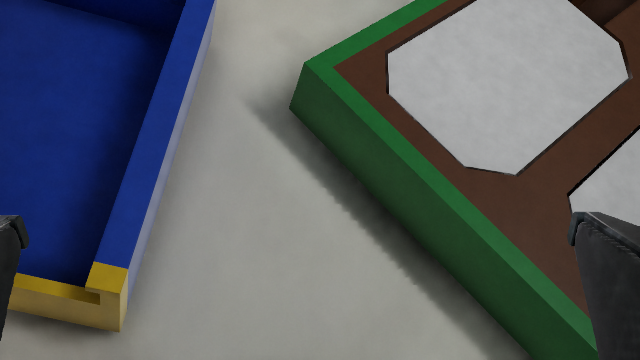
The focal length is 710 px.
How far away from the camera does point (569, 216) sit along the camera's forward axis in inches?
7.62

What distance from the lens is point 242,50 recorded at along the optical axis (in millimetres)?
227

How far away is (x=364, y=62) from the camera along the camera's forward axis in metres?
0.21

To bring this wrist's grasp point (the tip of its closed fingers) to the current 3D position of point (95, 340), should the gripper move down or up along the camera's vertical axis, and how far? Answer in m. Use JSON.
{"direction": "down", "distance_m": 0.031}

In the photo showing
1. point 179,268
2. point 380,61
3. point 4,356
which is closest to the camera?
point 4,356

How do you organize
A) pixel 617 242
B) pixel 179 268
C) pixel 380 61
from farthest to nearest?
pixel 380 61, pixel 179 268, pixel 617 242

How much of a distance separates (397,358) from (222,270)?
0.05 m

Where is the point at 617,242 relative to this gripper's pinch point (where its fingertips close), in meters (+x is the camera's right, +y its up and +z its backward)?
(0.043, -0.001, 0.015)

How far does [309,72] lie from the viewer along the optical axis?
0.659 ft

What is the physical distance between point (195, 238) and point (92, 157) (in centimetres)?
3.5

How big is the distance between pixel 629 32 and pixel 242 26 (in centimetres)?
13.3

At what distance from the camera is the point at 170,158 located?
0.19m

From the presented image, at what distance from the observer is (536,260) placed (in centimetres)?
18.3

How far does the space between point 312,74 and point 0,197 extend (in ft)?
0.29

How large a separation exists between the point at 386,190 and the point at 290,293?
41mm

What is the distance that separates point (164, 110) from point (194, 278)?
0.143ft

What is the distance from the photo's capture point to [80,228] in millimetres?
178

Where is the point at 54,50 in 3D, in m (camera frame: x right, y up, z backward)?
(-0.077, 0.038, -0.206)

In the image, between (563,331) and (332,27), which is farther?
(332,27)

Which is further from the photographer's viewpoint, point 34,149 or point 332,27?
point 332,27

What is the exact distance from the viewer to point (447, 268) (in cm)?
20.0

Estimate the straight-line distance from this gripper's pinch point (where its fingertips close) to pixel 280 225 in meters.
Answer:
0.09

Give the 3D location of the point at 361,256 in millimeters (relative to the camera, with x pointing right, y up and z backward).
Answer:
(12, -21, -197)

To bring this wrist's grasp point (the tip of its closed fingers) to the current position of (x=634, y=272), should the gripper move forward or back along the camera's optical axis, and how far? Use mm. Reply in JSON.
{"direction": "back", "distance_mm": 22}

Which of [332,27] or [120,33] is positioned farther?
[332,27]

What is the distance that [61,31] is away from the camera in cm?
21.0

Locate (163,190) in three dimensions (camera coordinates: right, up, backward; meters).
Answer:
(-0.042, -0.003, -0.191)
